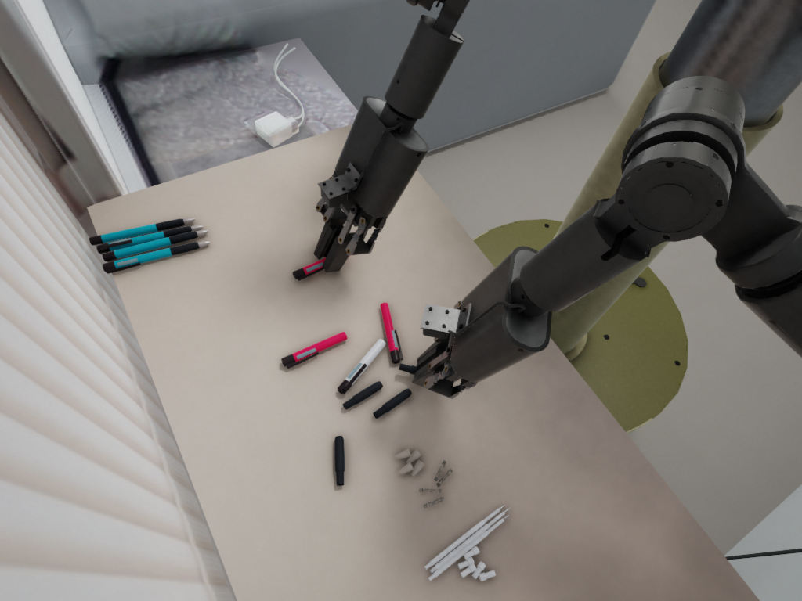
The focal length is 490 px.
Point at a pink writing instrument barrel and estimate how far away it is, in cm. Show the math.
Pixel: (323, 345)
Edge pixels: (282, 364), (346, 336)
Apparent span = sqrt((346 - 282)**2 + (364 - 336)**2) = 70 px
True span ~ 8.2 cm
Depth = focal length * true span / apparent span = 490 * 8.2 / 70 = 57.4 cm
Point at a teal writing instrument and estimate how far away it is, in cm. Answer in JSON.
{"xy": [114, 268], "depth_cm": 61.7}
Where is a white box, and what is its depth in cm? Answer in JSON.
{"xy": [284, 130], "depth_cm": 99.0}
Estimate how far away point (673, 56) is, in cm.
56.3
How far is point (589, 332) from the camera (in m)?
1.100
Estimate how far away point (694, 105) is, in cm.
28.9
